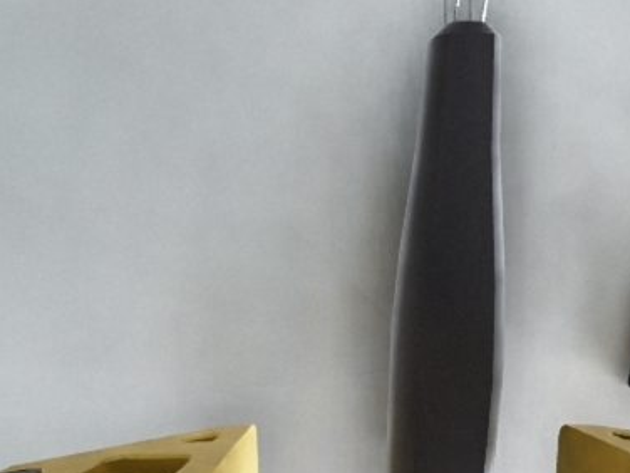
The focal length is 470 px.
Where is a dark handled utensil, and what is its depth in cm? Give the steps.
Location: (439, 210)
Opposite edges: (402, 233), (502, 237)
Size in the image = √((502 − 402)² + (237 − 233)²) = 100 px
Real size ≈ 1.6 cm
Depth = focal length × real size / size in the image = 470 × 1.6 / 100 = 7.5 cm
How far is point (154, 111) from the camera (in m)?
0.089
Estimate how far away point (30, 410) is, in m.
0.104
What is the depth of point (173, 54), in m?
0.086
